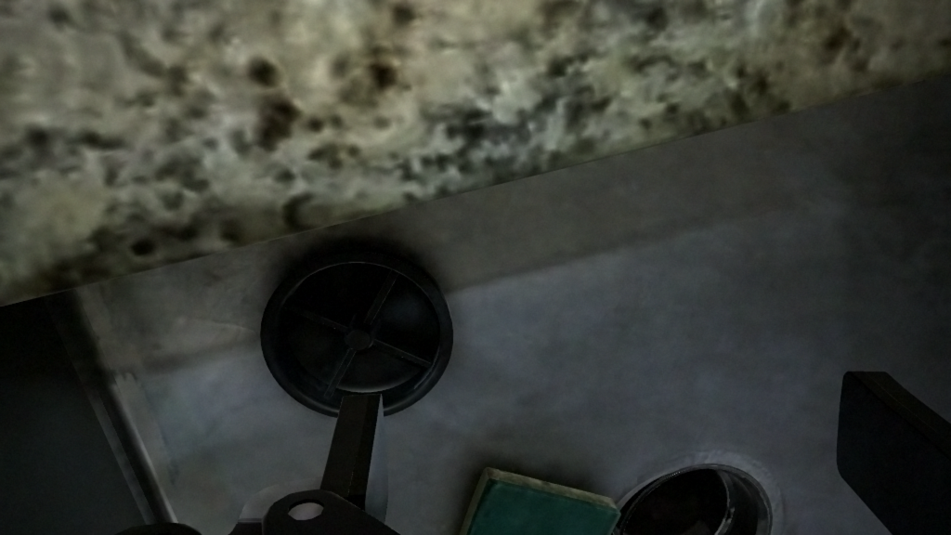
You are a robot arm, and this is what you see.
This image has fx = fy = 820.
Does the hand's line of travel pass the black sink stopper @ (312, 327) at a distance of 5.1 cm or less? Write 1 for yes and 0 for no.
0

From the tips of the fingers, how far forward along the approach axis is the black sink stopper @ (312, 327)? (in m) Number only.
0.193

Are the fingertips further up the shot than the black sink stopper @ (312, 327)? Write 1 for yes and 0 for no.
0

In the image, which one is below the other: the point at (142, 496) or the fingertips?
the point at (142, 496)

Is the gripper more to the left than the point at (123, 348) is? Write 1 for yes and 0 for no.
0

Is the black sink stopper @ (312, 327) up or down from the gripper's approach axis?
down

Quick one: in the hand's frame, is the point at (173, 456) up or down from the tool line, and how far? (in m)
0.115 down

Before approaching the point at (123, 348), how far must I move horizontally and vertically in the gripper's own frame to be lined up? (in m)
0.173 to the left, 0.058 down

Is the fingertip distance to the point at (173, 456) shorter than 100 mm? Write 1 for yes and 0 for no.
0

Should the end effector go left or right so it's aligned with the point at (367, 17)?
left

